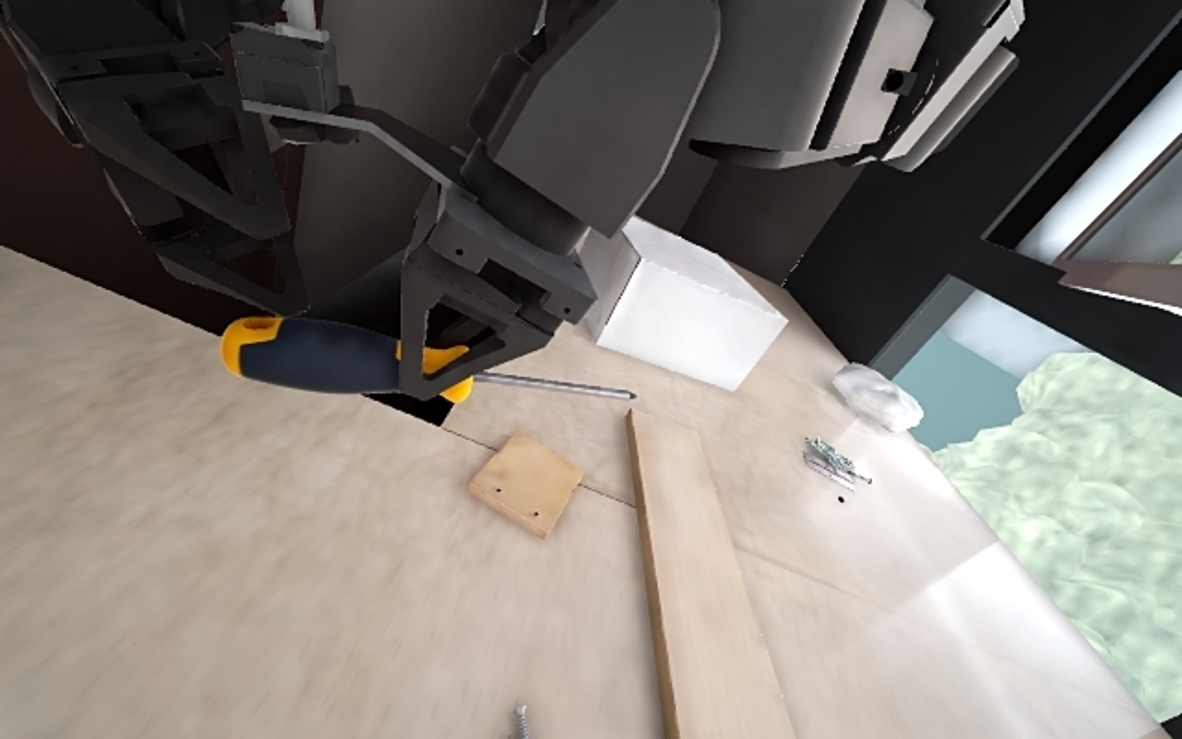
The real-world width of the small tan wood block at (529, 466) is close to 7 cm.
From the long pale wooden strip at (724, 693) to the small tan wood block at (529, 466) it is 20 cm.
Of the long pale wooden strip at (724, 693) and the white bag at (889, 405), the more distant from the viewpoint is the white bag.
